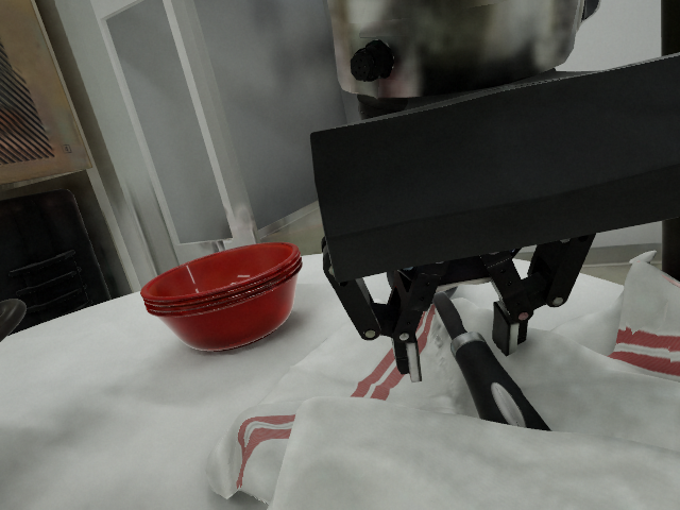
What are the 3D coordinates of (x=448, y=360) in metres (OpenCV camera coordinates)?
(0.076, 0.074, 0.299)

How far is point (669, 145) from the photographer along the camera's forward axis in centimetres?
9.2

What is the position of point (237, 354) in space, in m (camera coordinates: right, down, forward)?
(-0.097, 0.094, 0.406)

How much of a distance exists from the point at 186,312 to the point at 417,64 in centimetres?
30.7

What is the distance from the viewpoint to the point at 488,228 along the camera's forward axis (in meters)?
0.098

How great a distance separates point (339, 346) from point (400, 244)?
0.284 m

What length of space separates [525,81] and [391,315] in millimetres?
139

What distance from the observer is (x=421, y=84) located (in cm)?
13.6

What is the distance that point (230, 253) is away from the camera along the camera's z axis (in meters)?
0.512

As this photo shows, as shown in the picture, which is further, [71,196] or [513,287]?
[71,196]

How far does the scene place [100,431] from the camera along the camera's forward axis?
329 mm

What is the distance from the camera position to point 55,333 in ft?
1.937

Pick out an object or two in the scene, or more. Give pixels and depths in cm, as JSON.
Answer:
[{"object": "red bowl", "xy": [217, 281], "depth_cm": 50.5}]

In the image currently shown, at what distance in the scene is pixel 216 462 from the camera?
24.2 centimetres

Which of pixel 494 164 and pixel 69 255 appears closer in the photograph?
pixel 494 164

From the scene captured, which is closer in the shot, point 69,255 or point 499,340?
point 499,340

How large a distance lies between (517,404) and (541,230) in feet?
0.482

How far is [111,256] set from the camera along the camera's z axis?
100.1 centimetres
